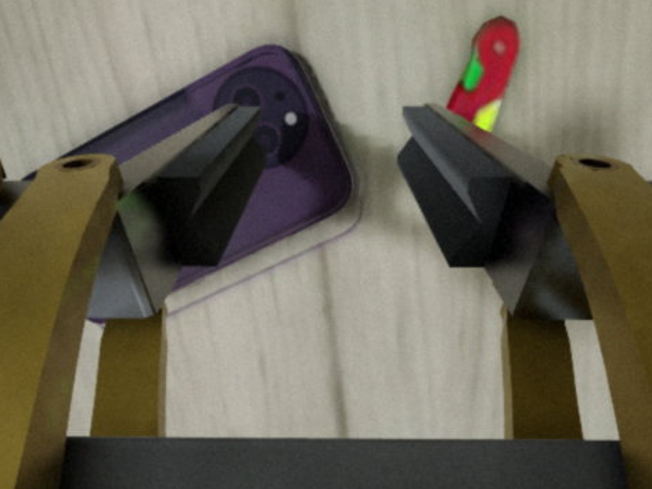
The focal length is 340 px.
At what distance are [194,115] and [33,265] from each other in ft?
0.447

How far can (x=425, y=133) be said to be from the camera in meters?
0.089

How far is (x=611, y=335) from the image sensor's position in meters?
0.025

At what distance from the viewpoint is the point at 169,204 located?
0.211ft

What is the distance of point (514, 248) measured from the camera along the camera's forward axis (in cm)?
6.0

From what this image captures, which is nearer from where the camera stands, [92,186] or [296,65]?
[92,186]

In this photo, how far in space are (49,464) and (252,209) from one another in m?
0.142

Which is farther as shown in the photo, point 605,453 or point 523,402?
point 523,402

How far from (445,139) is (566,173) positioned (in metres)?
0.039

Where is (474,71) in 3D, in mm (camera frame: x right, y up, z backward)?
(63, 74, -145)

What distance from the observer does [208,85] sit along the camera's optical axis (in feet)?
0.474

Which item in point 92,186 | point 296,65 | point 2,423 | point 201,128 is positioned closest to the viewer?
point 2,423

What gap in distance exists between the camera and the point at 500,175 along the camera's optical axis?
61mm

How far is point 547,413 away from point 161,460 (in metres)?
0.048

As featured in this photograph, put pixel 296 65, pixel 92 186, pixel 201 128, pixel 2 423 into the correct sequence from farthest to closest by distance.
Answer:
pixel 296 65 > pixel 201 128 > pixel 92 186 > pixel 2 423

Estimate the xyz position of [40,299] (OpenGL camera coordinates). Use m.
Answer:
(-0.021, -0.004, -0.025)

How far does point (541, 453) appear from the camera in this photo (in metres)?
0.020

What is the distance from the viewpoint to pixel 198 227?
7.0 centimetres

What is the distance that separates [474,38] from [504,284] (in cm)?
12.8

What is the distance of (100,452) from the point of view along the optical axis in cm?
2.0

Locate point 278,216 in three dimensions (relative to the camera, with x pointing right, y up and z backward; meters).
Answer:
(-0.022, 0.013, -0.156)

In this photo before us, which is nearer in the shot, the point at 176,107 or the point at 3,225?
the point at 3,225

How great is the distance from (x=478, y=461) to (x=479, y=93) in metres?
0.161
